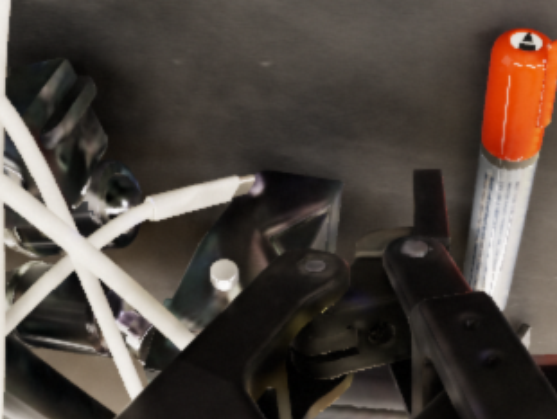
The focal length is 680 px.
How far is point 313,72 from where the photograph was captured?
0.628 feet

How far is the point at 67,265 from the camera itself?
0.574 ft

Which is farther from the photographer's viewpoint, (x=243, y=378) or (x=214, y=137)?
(x=214, y=137)

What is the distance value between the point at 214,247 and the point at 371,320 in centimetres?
9.4

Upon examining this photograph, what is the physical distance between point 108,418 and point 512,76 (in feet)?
0.646

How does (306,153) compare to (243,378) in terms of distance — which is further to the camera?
(306,153)

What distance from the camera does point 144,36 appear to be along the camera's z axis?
18.9 centimetres

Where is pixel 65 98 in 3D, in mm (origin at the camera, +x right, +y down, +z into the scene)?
(-61, -31, 186)

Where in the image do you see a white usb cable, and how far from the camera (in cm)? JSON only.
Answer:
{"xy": [61, 270], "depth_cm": 17.4}

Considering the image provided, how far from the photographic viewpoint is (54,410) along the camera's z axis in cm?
22.3

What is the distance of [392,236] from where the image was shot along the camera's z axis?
13.8 centimetres

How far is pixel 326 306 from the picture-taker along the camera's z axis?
11.5 cm

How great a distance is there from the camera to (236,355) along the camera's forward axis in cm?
9.9

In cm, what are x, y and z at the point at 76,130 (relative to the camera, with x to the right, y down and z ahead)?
(-5.9, -2.2, 19.2)

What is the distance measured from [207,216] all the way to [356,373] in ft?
0.321

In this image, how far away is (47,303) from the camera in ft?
0.689

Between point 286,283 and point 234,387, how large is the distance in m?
0.027
